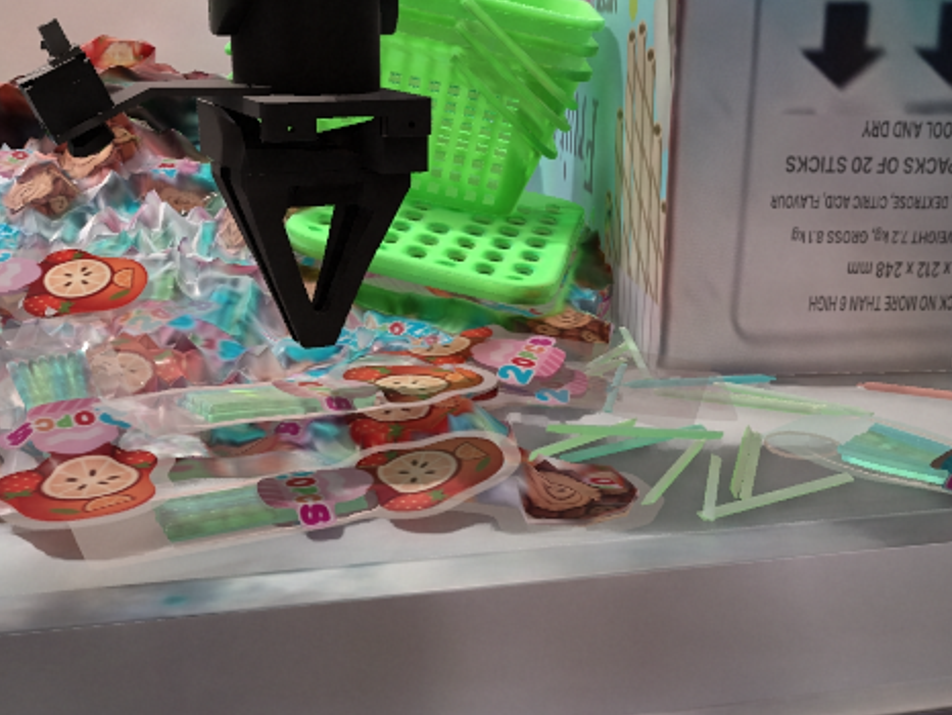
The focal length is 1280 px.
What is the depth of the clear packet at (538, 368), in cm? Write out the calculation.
Actual span: about 13.6 cm
Edges: (418, 347), (702, 398)
Span in the image = sqrt((702 - 418)^2 + (398 - 347)^2) = 289 px
Distance = focal length * actual span / span in the image = 1280 * 13.6 / 289 = 60.2 cm
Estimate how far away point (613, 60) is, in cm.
71.9
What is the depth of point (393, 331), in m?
0.637
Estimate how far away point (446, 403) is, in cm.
54.1
